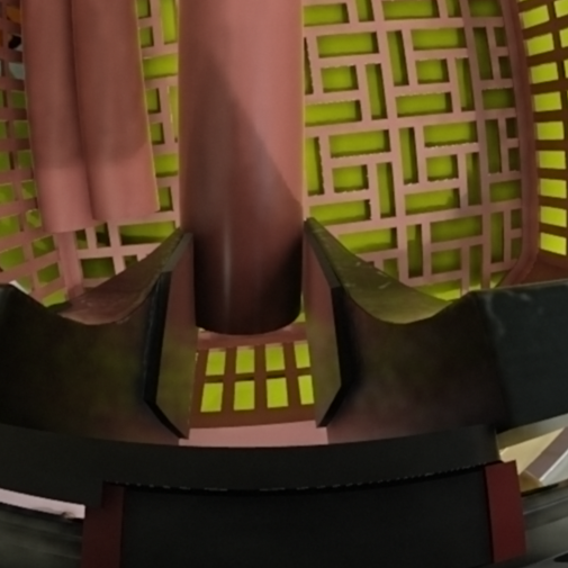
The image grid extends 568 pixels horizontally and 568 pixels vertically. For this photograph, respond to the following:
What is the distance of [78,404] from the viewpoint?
5.1 centimetres

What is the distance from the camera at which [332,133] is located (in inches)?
9.49

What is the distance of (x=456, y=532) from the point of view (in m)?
0.029

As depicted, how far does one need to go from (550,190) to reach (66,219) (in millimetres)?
290

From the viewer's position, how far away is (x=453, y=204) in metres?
0.261

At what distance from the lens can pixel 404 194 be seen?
253 mm

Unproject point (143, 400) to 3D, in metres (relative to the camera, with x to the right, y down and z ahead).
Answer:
(-0.025, 0.023, 0.083)

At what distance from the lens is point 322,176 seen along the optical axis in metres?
0.253

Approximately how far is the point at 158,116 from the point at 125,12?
0.061 meters

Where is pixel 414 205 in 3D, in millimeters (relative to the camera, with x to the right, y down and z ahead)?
(76, -43, 260)

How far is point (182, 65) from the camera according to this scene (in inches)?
4.28

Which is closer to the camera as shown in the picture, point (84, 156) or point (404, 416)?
point (404, 416)

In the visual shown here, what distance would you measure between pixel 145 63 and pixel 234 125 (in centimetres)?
16.0

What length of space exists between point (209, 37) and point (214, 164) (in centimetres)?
3.2

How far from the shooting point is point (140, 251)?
25.7 cm

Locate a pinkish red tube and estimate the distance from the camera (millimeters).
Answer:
(128, 153), 207 millimeters

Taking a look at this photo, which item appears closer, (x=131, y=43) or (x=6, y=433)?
(x=6, y=433)

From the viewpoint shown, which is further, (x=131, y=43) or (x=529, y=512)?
(x=131, y=43)
